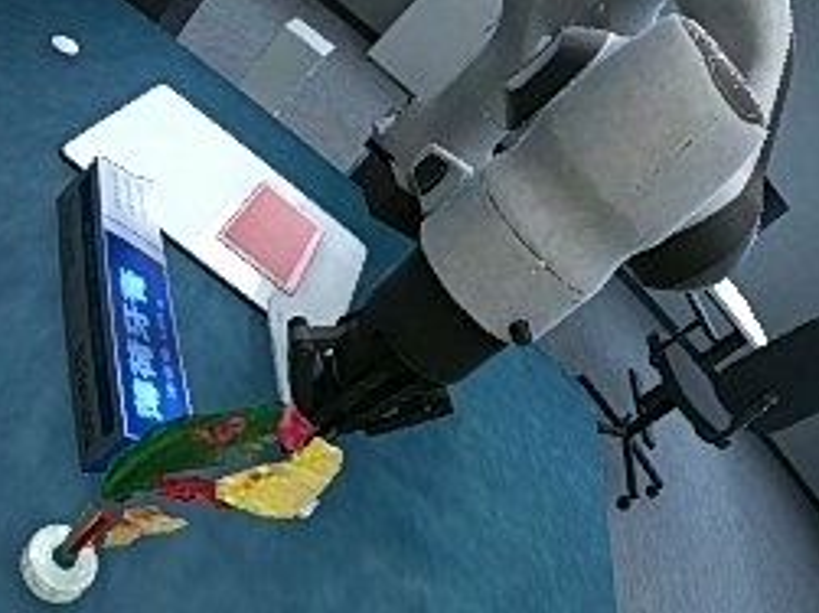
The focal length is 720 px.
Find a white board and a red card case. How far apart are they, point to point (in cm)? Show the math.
White board: at (187, 164), depth ≈ 62.9 cm
Red card case: at (282, 226), depth ≈ 66.3 cm
Difference across the image ≈ 10.2 cm
Depth difference = 66.3 − 62.9 = 3.4 cm
Straight-line distance = √(difference across the image² + depth difference²) = √(10.2² + 3.4²) = 10.8 cm
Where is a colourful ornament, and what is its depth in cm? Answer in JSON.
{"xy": [53, 575], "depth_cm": 32.5}
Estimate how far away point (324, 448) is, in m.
0.250
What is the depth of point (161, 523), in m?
0.295
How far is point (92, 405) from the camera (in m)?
0.396
